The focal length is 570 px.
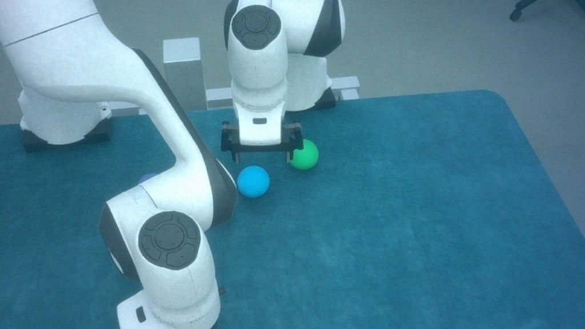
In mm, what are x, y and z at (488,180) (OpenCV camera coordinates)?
(402, 33, 1177)

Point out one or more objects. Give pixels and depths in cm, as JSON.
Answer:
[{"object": "large blue ball", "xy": [247, 184], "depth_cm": 109.4}]

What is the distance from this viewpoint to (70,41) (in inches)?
24.33

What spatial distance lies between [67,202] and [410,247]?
665mm

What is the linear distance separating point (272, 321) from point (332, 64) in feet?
5.671

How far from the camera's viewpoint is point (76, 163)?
1.187 meters

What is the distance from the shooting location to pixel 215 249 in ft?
3.471

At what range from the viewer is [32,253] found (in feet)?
3.429

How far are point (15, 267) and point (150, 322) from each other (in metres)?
0.436

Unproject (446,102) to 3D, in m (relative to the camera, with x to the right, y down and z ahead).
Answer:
(0.356, -0.143, 1.328)

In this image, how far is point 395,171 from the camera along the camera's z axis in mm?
1190

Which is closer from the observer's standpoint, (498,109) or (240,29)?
(240,29)

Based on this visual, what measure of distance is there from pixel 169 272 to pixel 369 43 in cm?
217.0

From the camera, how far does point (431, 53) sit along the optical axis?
102.04 inches

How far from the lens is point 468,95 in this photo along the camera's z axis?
1.346 m

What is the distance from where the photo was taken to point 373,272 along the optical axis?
3.388ft

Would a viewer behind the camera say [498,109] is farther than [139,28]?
No

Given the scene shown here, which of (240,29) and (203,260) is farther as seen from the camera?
(240,29)
